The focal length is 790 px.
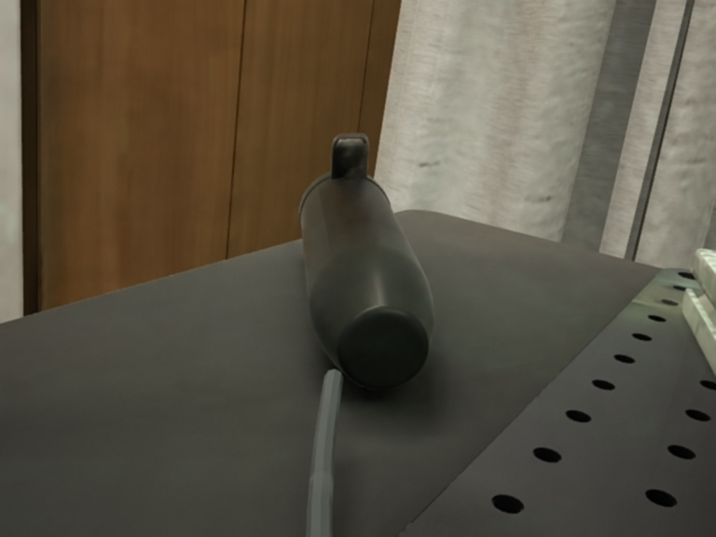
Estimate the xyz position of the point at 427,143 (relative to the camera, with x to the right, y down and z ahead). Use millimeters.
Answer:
(73, -132, 830)

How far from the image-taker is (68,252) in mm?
1357

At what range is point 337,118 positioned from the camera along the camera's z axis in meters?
1.642

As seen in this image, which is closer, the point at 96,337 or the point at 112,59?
the point at 96,337

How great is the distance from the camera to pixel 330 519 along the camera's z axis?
0.141m

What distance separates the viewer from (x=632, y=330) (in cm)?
27.1

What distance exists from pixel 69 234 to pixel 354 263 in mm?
1224

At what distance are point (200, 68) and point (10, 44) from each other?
1.296 feet

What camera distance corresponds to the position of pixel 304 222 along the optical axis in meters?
0.315

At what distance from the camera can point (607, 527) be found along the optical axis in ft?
0.512

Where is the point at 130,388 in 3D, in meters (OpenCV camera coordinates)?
(-0.063, 0.033, 0.217)

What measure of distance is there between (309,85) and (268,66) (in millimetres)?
103

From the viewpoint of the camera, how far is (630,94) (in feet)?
2.677

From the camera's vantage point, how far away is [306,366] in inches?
9.59

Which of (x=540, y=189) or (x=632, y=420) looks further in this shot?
(x=540, y=189)

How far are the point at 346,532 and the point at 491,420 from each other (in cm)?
7.1

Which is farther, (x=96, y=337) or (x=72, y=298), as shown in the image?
(x=72, y=298)
